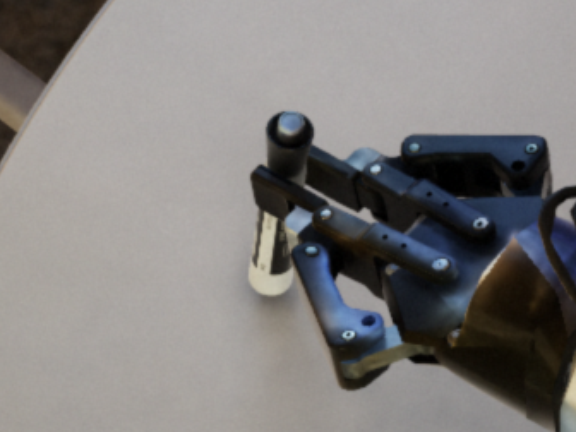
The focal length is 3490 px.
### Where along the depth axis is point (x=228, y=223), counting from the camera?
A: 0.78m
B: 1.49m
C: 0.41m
B

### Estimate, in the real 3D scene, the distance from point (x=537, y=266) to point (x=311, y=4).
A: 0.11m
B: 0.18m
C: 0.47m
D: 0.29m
D

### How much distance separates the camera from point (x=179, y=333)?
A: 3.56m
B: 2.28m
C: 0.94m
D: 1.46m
D

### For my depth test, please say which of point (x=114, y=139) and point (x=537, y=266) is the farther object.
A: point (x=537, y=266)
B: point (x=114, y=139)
B

